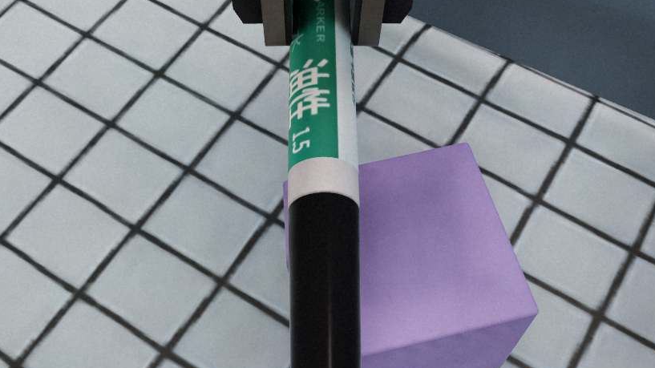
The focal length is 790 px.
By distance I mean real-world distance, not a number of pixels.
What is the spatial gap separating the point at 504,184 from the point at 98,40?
0.710 ft

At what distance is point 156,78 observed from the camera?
394 mm

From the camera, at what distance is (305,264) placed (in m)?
0.15

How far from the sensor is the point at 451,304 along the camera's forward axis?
0.847 ft

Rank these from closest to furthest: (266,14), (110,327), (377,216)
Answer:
(266,14), (377,216), (110,327)

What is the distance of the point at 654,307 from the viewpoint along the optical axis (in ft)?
1.10

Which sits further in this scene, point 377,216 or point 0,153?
point 0,153

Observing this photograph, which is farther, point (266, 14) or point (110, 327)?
point (110, 327)

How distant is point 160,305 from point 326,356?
0.20m

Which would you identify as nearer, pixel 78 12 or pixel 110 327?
pixel 110 327

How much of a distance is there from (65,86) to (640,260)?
28.2 centimetres

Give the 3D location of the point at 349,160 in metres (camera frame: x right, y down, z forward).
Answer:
(0.005, -0.005, 0.167)

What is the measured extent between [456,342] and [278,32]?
0.13 meters

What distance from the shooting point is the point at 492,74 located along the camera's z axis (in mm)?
400

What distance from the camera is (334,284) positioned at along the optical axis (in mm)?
150

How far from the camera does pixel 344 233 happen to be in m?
0.16

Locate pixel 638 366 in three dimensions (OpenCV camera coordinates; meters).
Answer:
(0.127, 0.075, 0.323)

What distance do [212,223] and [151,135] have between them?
0.187ft

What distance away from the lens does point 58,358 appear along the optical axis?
0.32 meters

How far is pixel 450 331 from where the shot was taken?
0.25 meters

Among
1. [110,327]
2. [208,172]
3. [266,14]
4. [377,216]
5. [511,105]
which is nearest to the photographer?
[266,14]

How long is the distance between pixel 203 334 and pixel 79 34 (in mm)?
179

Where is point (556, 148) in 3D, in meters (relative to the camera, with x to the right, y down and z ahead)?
(0.109, -0.017, 0.378)
